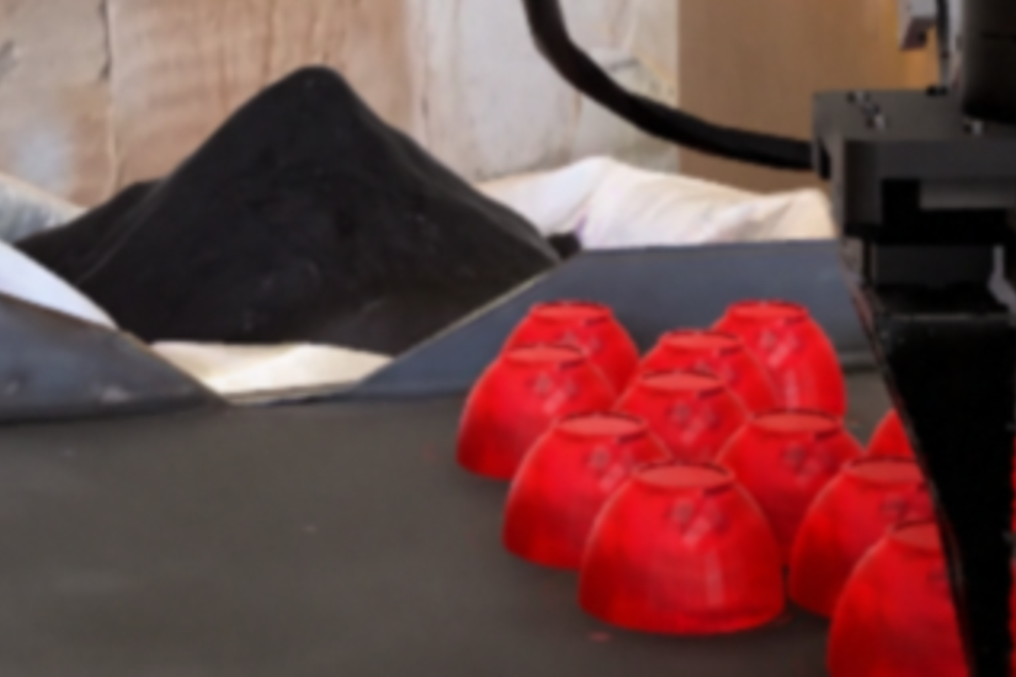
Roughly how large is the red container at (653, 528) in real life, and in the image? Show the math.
Physical size: about 3.7 cm
Edge pixels: (587, 546), (776, 546)
Size in the image = 776 - 587 = 189 px
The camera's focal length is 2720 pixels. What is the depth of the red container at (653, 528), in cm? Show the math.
Distance = focal length * physical size / size in the image = 2720 * 3.7 / 189 = 53.2 cm
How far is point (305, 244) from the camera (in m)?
0.847
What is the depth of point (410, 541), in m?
0.584
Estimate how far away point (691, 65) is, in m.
1.233
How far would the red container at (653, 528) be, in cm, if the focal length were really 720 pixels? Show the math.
Distance = focal length * physical size / size in the image = 720 * 3.7 / 189 = 14.1 cm
